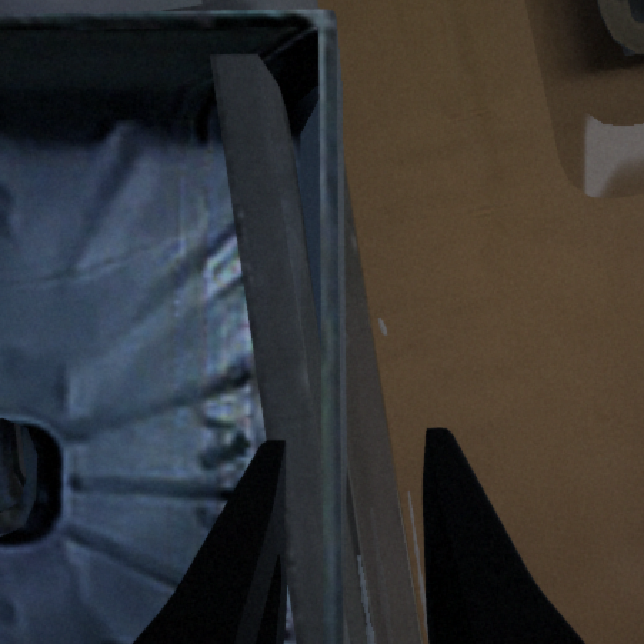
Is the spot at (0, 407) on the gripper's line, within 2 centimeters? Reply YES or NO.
NO.
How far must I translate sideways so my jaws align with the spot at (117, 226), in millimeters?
From here, 40 millimeters to the left.
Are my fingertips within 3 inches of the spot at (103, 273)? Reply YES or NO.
YES.
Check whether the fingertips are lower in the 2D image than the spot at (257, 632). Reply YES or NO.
NO.
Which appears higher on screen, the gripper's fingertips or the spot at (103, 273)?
The spot at (103, 273) is higher in the frame.
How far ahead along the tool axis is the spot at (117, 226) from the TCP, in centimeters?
About 3.5 centimeters along the axis.
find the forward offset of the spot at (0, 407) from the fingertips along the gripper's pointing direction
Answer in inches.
0.6 inches along the approach axis.
